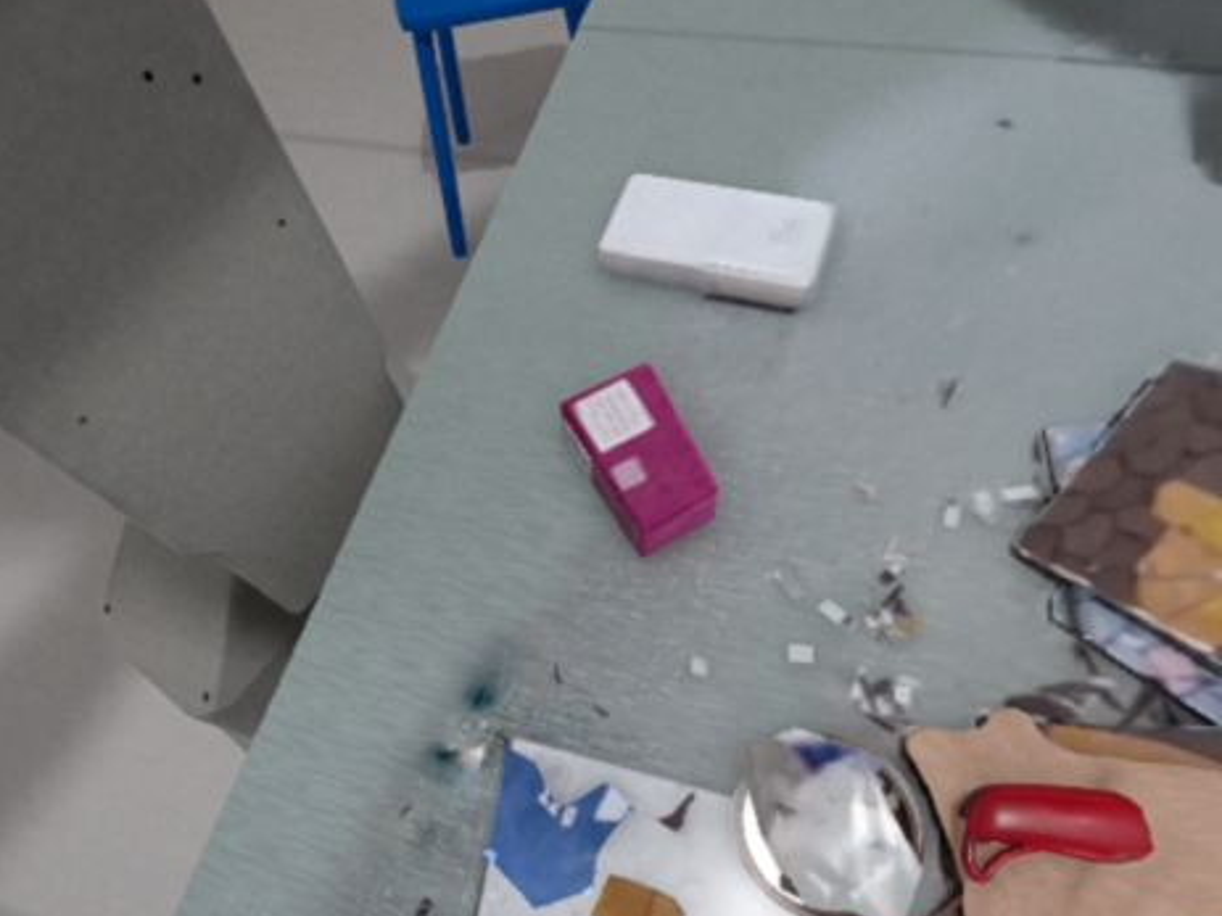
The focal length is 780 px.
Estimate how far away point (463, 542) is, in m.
0.463
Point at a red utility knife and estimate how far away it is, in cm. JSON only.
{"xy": [988, 806], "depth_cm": 33.7}
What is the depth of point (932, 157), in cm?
52.3
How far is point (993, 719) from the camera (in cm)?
36.5
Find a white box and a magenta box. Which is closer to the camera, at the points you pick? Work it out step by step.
White box: pixel (732, 262), depth ≈ 48.5 cm
Magenta box: pixel (640, 421), depth ≈ 43.5 cm
Depths: 43.5 < 48.5
Answer: magenta box
